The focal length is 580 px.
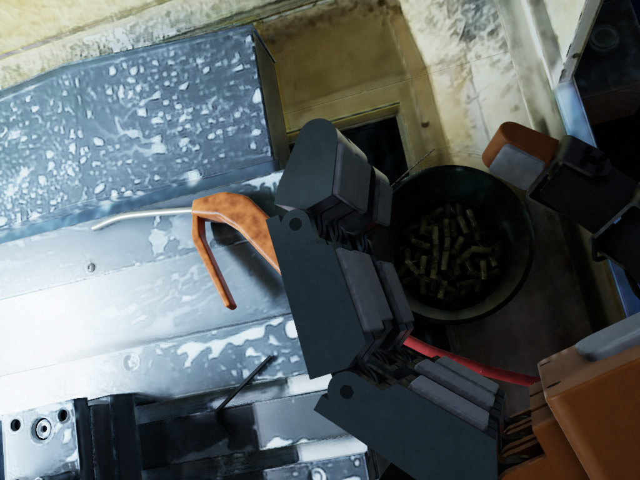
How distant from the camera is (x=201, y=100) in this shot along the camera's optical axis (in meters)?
0.69

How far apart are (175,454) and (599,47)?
23.45 inches

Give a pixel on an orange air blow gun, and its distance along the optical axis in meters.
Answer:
(237, 209), 0.487 meters

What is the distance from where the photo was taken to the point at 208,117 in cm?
68.6

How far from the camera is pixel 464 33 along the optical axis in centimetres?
84.1

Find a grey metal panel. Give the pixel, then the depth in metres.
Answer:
(217, 85), 0.695 metres

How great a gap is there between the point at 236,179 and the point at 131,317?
213 mm

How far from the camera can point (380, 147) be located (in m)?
1.03

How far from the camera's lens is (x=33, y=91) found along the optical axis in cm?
73.0

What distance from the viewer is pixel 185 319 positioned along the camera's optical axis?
20.00 inches

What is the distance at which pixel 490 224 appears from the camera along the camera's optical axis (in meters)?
0.74

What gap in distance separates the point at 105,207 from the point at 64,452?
1.191ft

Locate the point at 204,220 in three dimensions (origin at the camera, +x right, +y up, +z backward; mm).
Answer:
(-102, 17, -512)

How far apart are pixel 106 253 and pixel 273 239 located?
368mm

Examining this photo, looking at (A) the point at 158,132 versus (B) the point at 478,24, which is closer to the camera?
(A) the point at 158,132

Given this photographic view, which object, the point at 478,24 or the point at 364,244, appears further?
the point at 478,24

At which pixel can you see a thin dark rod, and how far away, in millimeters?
(246, 382), 450 millimeters

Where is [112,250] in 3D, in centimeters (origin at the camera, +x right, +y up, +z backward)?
(-19.3, -1.0, -53.8)

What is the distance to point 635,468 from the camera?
0.17 meters
